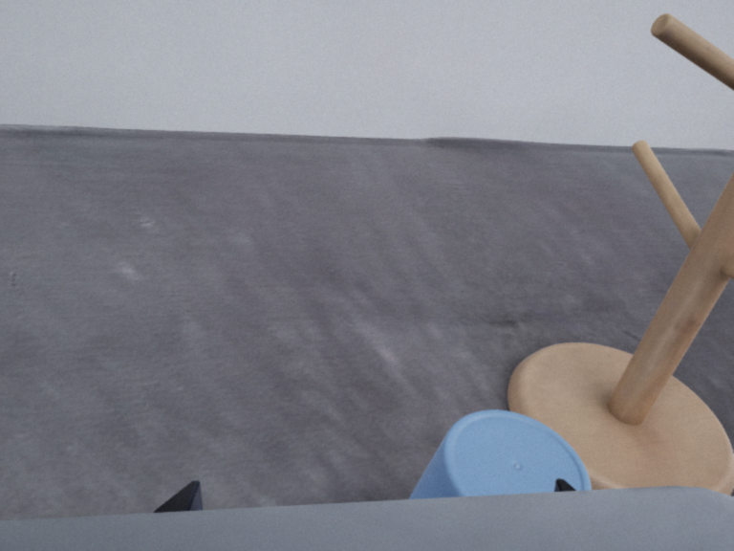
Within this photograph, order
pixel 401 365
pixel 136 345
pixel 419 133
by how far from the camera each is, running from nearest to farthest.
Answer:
pixel 136 345 < pixel 401 365 < pixel 419 133

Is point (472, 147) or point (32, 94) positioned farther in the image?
point (472, 147)

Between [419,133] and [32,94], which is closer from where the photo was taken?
[32,94]

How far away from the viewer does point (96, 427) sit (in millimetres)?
339

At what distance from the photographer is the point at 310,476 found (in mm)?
336

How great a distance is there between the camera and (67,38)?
1.967 ft

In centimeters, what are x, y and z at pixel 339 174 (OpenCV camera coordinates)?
(-2.9, -10.8, 65.9)

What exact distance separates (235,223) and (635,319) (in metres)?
0.353

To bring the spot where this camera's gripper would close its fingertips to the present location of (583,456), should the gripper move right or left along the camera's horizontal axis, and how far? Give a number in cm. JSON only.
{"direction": "right", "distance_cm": 12.5}

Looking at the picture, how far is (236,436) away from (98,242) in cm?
22.3

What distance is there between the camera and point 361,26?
26.88 inches

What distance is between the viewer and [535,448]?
23.6 centimetres

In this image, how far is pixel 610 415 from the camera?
1.308 ft

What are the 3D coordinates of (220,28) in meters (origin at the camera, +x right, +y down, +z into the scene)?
(-0.152, -0.256, 0.638)

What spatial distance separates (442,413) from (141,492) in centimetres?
18.2

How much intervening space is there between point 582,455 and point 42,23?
60.0 centimetres

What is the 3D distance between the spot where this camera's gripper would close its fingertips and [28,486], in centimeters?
23.0

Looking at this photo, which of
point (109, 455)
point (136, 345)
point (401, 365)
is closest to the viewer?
point (109, 455)

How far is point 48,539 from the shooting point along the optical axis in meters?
0.031

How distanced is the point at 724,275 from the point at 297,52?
0.503 metres

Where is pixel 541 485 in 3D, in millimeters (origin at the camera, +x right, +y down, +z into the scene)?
(63, 75, 221)

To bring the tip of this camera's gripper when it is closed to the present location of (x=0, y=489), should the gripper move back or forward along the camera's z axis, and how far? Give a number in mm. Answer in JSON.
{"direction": "forward", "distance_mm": 143}

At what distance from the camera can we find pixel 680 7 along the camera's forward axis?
0.798 meters

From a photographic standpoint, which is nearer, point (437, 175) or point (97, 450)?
point (97, 450)

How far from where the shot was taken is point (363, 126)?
75.5cm

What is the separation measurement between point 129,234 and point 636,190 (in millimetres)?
597

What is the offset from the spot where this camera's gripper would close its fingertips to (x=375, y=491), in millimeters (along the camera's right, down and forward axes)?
(2, 61, 179)
